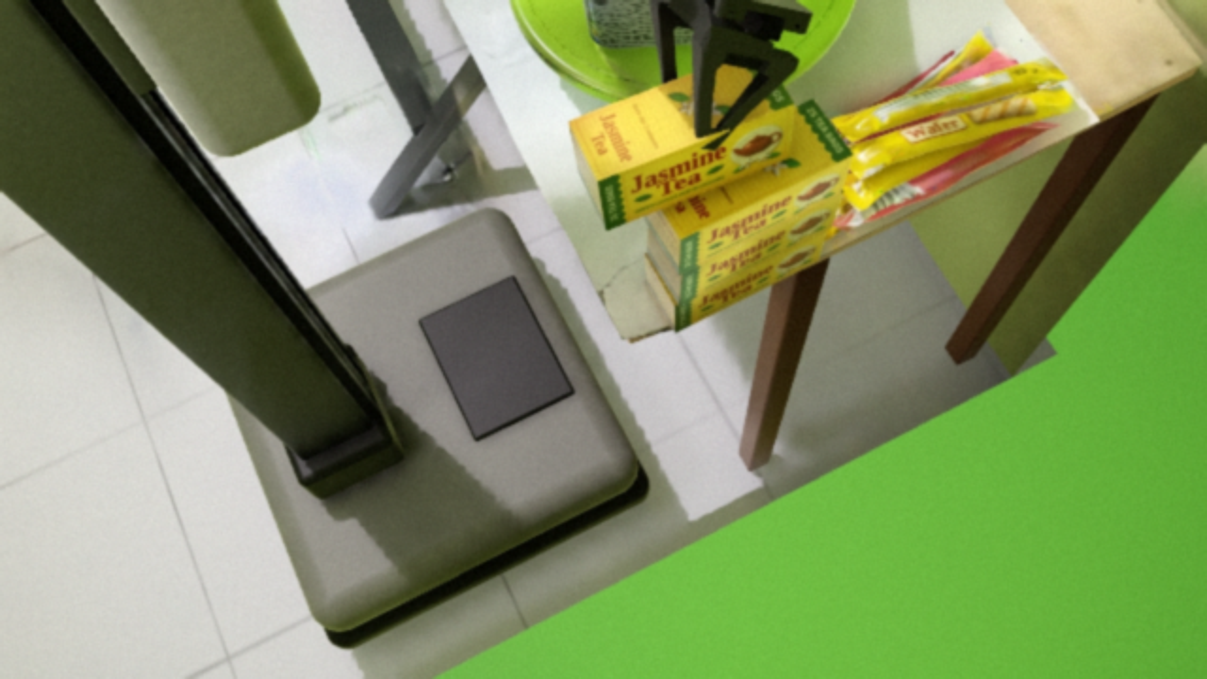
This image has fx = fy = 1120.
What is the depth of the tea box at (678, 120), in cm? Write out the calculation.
True size ≈ 7.9 cm
Edges: (664, 83), (706, 190)
Size in pixels = sqrt((706 - 664)^2 + (190 - 83)^2) = 115 px
Distance from the camera = focal length * true size / size in pixels = 1120 * 7.9 / 115 = 76.9 cm
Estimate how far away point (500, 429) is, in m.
1.50
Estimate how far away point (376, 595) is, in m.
1.44
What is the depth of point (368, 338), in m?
1.56
